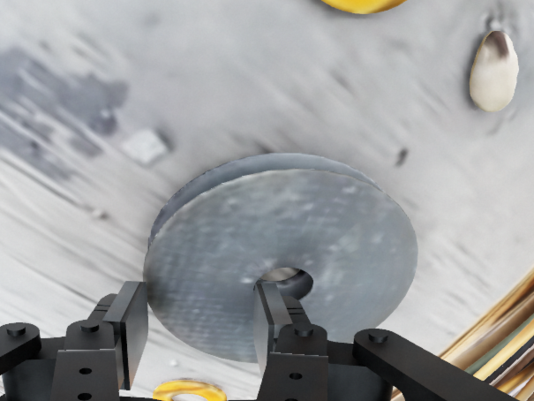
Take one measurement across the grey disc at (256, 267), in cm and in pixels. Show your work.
Physical size: about 9.3 cm
Opposite edges: (147, 292), (415, 233)
Size in the image = sqrt((415 - 147)^2 + (292 - 233)^2) = 274 px
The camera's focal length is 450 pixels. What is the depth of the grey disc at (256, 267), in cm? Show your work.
Depth = focal length * physical size / size in the image = 450 * 9.3 / 274 = 15.3 cm
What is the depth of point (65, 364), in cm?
7.8
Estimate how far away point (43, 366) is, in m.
0.097
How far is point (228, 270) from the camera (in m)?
0.145
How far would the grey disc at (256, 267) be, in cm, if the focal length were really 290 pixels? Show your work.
Depth = focal length * physical size / size in the image = 290 * 9.3 / 274 = 9.8 cm
